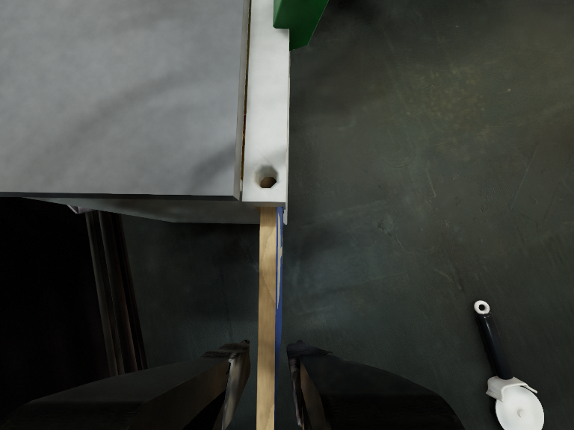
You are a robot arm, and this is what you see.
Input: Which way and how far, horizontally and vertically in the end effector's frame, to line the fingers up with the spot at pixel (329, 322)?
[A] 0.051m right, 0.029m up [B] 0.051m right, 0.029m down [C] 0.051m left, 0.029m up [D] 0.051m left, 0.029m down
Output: [B] 0.051m right, 0.029m down
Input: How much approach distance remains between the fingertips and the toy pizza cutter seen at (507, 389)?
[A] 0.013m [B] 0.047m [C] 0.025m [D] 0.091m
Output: [D] 0.091m
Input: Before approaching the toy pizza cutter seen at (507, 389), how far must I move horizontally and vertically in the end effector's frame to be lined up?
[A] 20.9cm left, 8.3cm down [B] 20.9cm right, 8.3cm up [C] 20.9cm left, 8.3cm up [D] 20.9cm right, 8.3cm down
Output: [D] 20.9cm right, 8.3cm down
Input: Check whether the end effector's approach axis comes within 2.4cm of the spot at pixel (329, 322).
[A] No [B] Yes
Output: [A] No
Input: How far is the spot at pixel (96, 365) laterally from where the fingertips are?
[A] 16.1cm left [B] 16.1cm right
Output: [A] 16.1cm left
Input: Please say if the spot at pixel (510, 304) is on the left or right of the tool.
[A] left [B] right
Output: [B] right
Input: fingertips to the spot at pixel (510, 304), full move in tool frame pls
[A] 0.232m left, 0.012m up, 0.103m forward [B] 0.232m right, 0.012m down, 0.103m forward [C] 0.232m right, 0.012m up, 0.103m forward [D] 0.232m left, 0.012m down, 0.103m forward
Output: [B] 0.232m right, 0.012m down, 0.103m forward
